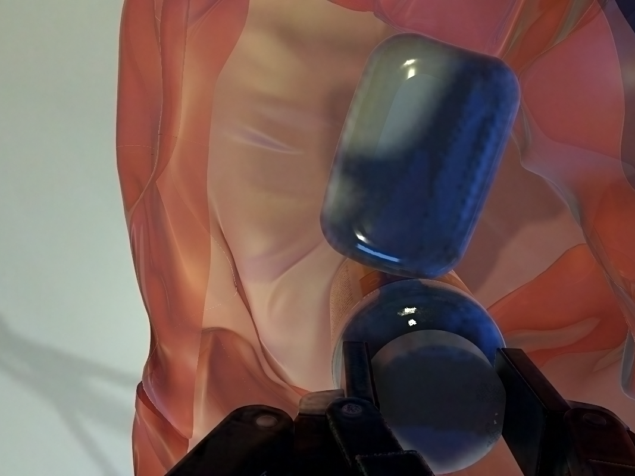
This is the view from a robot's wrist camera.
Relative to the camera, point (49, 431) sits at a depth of 26.7 cm.
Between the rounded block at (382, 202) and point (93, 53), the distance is 15.6 cm.
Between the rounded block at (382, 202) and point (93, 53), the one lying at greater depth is point (93, 53).
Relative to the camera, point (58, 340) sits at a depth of 25.7 cm.
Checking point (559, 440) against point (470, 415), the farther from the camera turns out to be point (470, 415).
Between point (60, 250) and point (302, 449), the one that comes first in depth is point (302, 449).
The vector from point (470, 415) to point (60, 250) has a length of 18.8 cm.
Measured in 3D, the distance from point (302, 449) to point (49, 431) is 20.4 cm.
